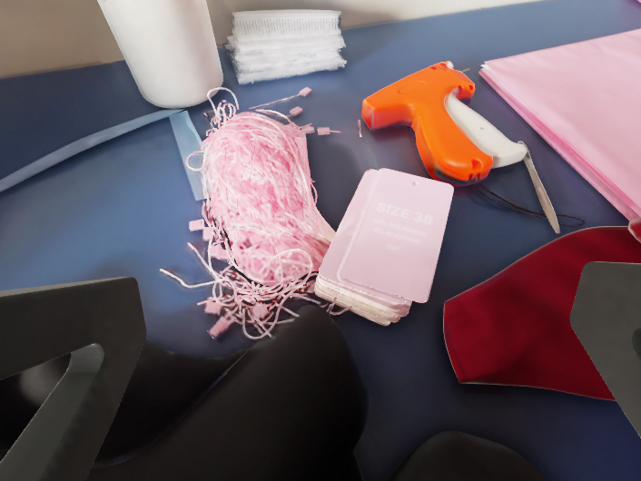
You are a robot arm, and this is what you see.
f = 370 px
The distance between the lens and pixel (185, 379) is 19 centimeters.
The estimated distance from pixel (19, 417) to pixel (261, 271) is 13 centimeters.
Pixel (19, 417) sits 16 centimeters from the camera.
Relative to the camera, pixel (440, 470) sits at a depth of 16 centimeters.
Pixel (152, 456) is at a depth of 15 centimeters.
Taking depth into account, pixel (440, 470) and pixel (185, 379) are 13 centimeters apart.
